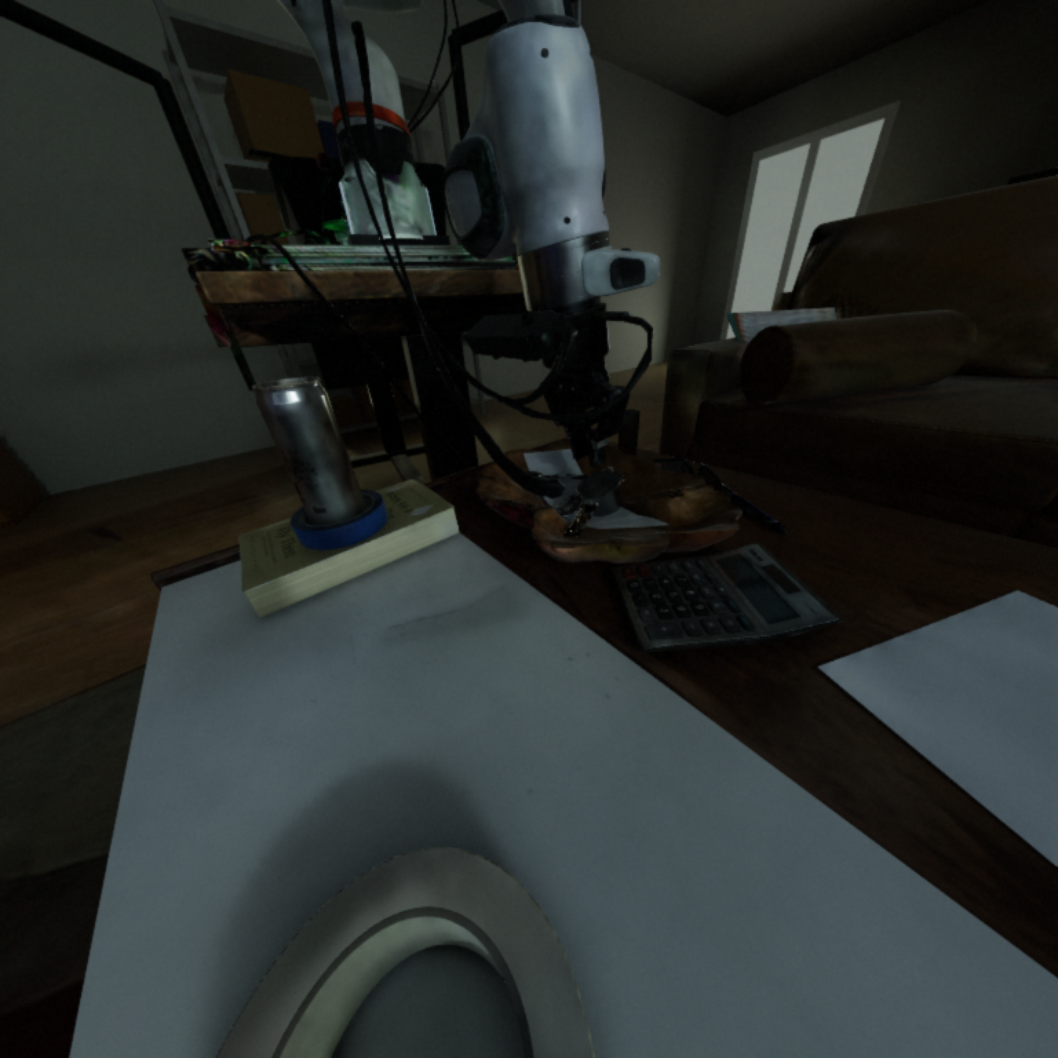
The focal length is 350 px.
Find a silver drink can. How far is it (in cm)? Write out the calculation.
Location: (296, 426)
Endpoints: (285, 379), (335, 523)
Apparent size = √((335 − 285)² + (523 − 379)²) = 152 px
True size ≈ 14.3 cm
Distance = focal length × true size ÷ apparent size = 350 × 14.3 ÷ 152 = 32.9 cm
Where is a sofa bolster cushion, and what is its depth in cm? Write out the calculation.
Location: (813, 357)
Endpoints: (854, 318), (862, 392)
Apparent size = √((862 − 854)² + (392 − 318)²) = 74 px
True size ≈ 16.8 cm
Distance = focal length × true size ÷ apparent size = 350 × 16.8 ÷ 74 = 79.5 cm
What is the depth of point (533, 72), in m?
0.25
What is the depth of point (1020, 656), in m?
0.24
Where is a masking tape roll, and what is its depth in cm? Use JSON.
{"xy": [440, 909], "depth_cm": 12.9}
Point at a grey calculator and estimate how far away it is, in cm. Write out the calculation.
Location: (681, 613)
Endpoints: (627, 615), (807, 585)
Apparent size = √((807 − 627)² + (615 − 585)²) = 182 px
True size ≈ 14.2 cm
Distance = focal length × true size ÷ apparent size = 350 × 14.2 ÷ 182 = 27.3 cm
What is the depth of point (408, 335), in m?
0.61
